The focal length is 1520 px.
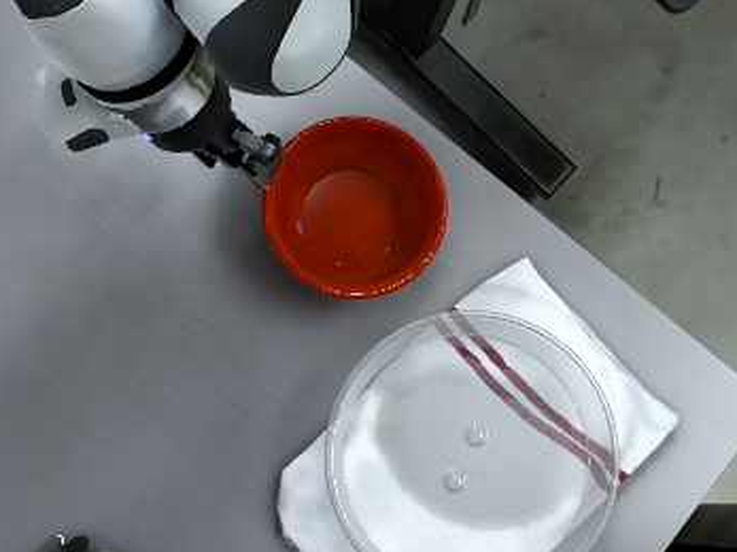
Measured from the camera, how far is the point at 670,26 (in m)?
2.423

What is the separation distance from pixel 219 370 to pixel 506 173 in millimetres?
1086

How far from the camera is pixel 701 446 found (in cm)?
138.9

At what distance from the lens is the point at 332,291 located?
1319mm

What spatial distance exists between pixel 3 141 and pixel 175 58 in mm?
390

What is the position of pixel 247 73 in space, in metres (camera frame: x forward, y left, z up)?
(0.961, 0.076, 0.127)

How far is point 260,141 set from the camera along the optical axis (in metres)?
1.162

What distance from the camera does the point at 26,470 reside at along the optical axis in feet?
4.373

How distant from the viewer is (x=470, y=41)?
2389mm

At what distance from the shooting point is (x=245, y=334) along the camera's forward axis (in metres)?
1.368

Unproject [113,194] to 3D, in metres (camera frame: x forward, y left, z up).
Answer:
(1.377, 0.228, 0.073)

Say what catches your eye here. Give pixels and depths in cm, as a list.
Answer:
- red bowl [366,217]: 138.7 cm
- clear container [461,419]: 136.7 cm

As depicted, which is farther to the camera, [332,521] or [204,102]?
[332,521]

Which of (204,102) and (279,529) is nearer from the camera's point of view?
(204,102)

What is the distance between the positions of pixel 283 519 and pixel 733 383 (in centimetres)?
43.6

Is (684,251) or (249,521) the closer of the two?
(249,521)

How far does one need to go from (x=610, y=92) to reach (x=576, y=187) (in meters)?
0.167

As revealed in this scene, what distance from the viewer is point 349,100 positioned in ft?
4.626
